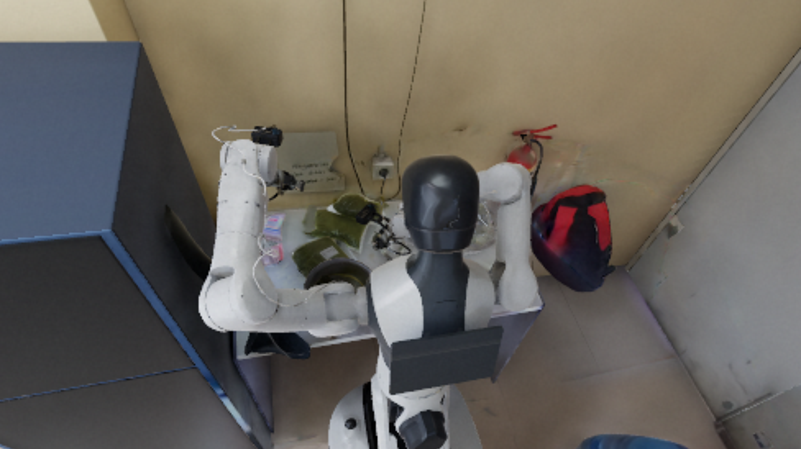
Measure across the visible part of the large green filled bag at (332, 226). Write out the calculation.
Physical size ≈ 23.0 cm
Edge pixels: (305, 218), (361, 236)
Size in pixels = √((361 - 305)² + (236 - 218)²) = 59 px
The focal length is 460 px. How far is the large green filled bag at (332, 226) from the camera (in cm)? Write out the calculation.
Distance = focal length × physical size / size in pixels = 460 × 23.0 / 59 = 179.3 cm
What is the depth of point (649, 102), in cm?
189.8
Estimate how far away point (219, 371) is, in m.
1.289
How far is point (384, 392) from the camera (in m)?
1.373
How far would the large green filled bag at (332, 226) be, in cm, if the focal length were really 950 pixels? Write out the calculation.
Distance = focal length × physical size / size in pixels = 950 × 23.0 / 59 = 370.3 cm
